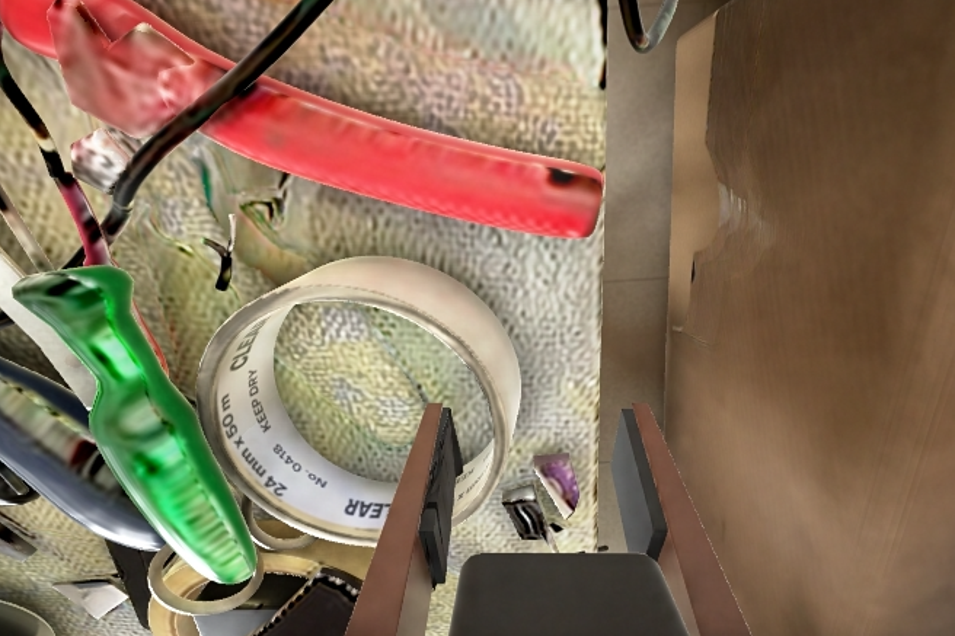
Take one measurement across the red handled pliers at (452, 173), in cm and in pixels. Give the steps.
Physical size ≈ 8.5 cm
Edge pixels: (218, 108), (599, 215)
Apparent size = sqrt((599 - 218)^2 + (215 - 108)^2) = 396 px
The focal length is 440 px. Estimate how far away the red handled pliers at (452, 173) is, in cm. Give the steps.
Depth = focal length * physical size / apparent size = 440 * 8.5 / 396 = 9.4 cm
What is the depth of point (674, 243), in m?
0.847
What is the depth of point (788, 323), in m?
0.494
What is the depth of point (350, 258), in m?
0.129
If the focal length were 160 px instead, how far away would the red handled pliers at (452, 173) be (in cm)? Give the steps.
Depth = focal length * physical size / apparent size = 160 * 8.5 / 396 = 3.4 cm
